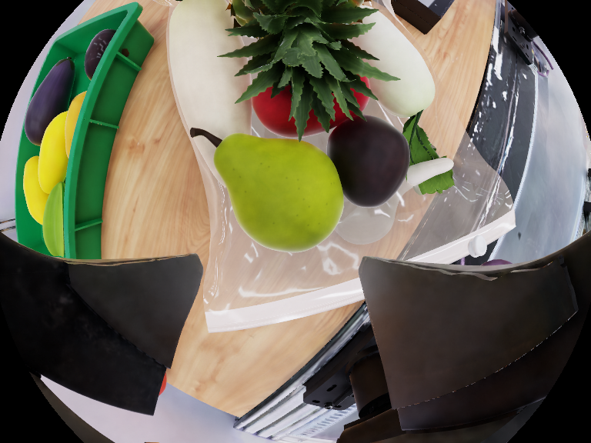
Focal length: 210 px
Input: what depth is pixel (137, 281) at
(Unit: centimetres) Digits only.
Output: 5.0
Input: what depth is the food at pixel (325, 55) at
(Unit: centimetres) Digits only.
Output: 6.5
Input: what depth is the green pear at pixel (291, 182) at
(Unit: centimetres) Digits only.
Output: 9.9
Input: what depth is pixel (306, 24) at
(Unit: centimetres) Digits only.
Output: 6.6
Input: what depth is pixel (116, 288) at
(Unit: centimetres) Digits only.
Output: 4.0
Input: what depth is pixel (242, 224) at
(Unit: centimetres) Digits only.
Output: 11.4
